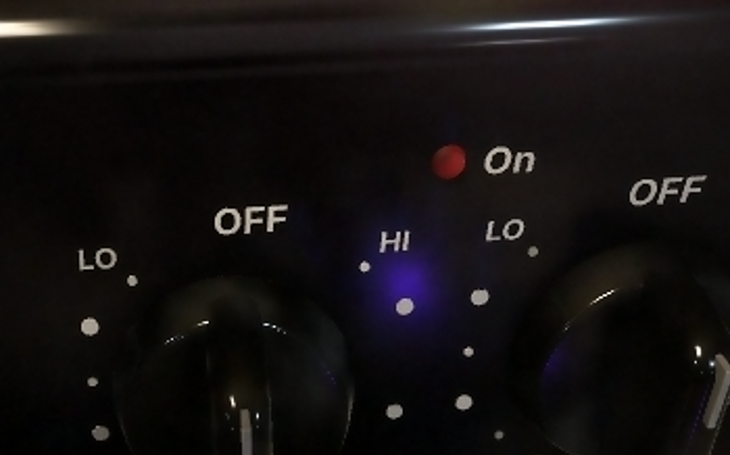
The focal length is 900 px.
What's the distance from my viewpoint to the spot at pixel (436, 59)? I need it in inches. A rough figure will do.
~6 inches
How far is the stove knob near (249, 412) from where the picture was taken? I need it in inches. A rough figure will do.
~5 inches
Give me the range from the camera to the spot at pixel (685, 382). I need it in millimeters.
~155 millimeters
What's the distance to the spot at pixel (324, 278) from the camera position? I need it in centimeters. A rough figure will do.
~16 centimeters
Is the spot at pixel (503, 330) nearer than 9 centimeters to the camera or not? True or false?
false
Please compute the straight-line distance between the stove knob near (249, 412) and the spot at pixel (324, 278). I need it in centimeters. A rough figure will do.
~3 centimeters
